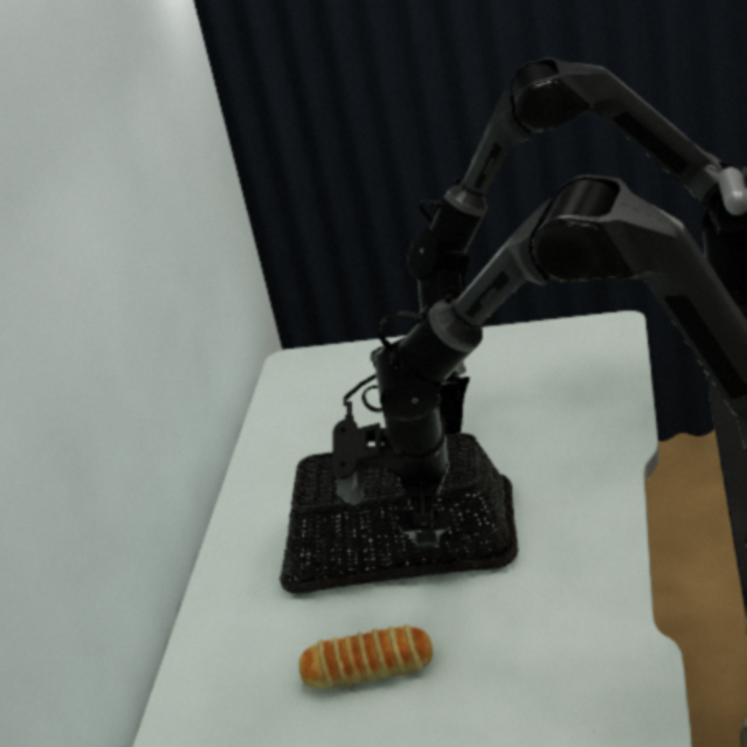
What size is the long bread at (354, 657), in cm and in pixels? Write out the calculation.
Actual size ≈ 14.7 cm
Opposite edges: (299, 668), (431, 644)
Apparent size = √((431 - 299)² + (668 - 644)²) = 134 px
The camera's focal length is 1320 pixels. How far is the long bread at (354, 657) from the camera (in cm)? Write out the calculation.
Distance from the camera = focal length × actual size / apparent size = 1320 × 14.7 / 134 = 144.8 cm
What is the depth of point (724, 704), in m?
2.337
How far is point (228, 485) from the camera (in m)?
1.871
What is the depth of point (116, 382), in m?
1.559
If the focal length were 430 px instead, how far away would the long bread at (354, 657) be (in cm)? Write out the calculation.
Distance from the camera = focal length × actual size / apparent size = 430 × 14.7 / 134 = 47.2 cm
